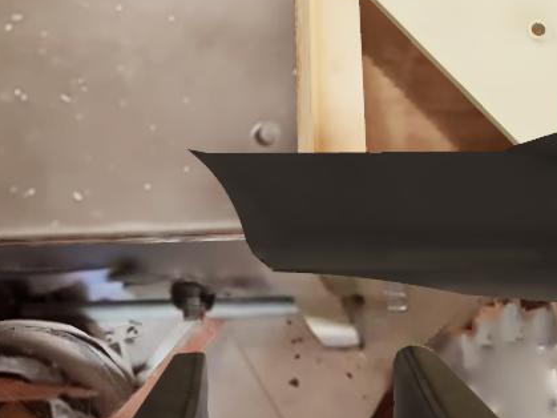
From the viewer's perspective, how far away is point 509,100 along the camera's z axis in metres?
0.176

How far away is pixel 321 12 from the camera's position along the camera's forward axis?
18.2 cm

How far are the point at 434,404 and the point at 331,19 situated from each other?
0.394 ft

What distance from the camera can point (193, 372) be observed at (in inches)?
3.81

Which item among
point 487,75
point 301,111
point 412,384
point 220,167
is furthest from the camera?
point 301,111

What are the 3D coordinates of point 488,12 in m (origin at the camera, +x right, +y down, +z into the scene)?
(0.055, -0.051, 0.181)

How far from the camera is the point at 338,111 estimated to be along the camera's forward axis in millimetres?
176

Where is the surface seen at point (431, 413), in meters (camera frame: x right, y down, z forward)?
(0.019, 0.025, 0.086)

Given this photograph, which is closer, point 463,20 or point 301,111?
point 463,20

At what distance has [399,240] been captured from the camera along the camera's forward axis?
0.060ft

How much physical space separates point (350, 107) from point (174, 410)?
109 millimetres

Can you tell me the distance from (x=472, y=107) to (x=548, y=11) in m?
0.044

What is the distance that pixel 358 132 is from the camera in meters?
0.175

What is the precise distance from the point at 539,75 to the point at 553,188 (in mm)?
173

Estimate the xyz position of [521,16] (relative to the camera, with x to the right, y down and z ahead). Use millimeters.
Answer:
(63, -50, 181)

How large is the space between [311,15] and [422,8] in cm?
2.9

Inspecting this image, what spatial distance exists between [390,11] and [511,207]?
171 mm

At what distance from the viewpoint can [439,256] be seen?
0.060ft

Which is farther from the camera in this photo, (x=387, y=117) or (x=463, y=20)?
(x=387, y=117)

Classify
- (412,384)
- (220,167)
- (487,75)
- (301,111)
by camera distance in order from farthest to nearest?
(301,111) → (487,75) → (412,384) → (220,167)

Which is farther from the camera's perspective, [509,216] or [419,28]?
[419,28]

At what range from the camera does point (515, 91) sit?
0.177 m

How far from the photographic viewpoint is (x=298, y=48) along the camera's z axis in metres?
0.213
